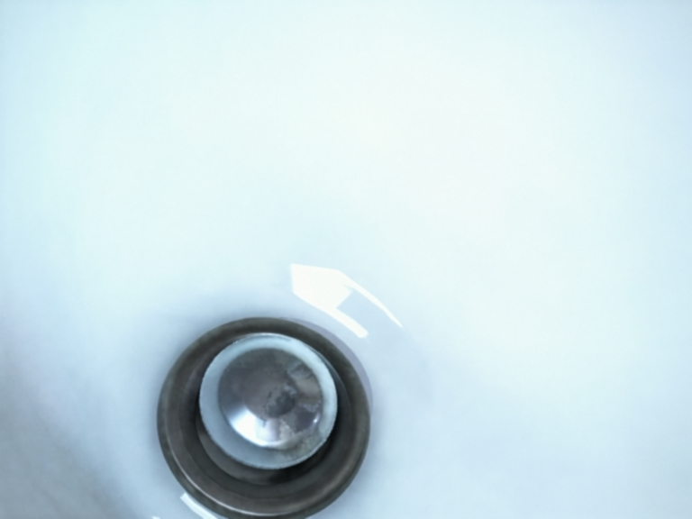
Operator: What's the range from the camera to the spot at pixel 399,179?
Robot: Around 28.2 cm
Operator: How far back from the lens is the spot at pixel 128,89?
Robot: Around 28.1 cm
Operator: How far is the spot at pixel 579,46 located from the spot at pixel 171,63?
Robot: Around 12.1 cm
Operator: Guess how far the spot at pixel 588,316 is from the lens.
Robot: Around 26.6 cm
